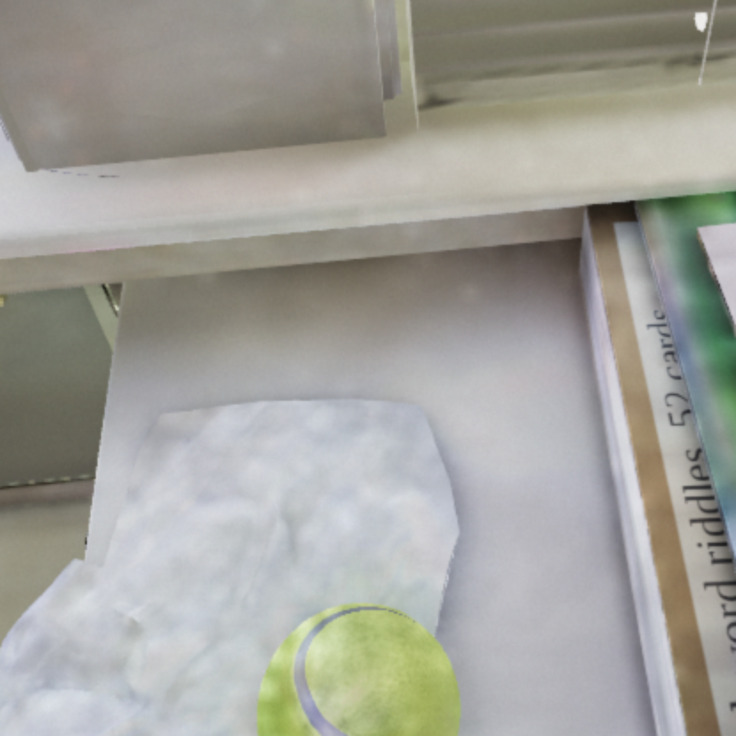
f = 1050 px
Q1. What's the z-distance of the surface at <447, 689> from the camera? Report lengths in millimeters. Return JSON.
A1. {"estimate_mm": 333}

Q2. What is the depth value of the surface at <144, 712>? Report lengths in millimeters. Return JSON.
A2. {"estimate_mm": 374}

Q3. Along the viewing direction, how far away is the tennis ball at <343, 728>? Report lengths in millimeters. Return JSON.
A3. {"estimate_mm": 316}

Q4. What's the camera's distance to the surface at <316, 339>? Report lengths in millimeters. Return JSON.
A4. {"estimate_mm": 475}

